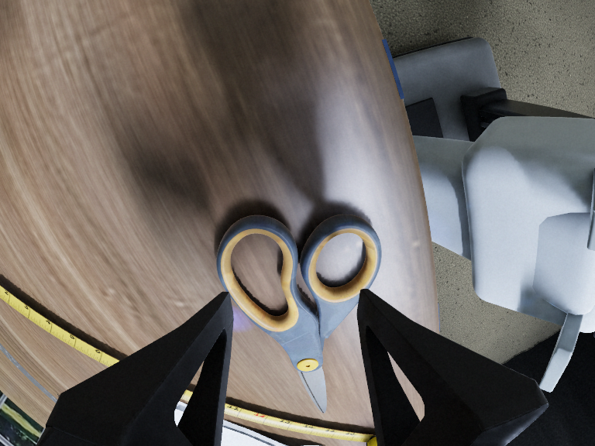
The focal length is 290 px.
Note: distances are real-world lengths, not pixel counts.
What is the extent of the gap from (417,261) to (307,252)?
0.217ft

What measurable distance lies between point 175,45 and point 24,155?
0.382 feet

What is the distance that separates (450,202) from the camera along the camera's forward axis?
1.532 feet

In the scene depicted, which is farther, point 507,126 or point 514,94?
point 514,94

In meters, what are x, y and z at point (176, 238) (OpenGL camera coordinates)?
(-0.063, -0.008, -0.142)

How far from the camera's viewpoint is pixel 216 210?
13.6 cm

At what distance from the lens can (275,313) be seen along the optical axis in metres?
0.166

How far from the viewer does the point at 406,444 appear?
0.188ft

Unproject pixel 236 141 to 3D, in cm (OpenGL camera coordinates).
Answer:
(-2.7, 3.6, -12.2)

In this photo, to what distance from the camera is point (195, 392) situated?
0.271 feet

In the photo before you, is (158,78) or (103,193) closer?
(158,78)

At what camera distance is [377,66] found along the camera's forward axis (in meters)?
0.109

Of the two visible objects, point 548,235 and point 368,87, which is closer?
point 368,87

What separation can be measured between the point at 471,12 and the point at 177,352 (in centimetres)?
125.1

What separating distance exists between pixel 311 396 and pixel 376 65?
0.227 m

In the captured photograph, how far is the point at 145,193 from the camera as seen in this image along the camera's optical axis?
13.1cm

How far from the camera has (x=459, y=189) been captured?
43.2 cm
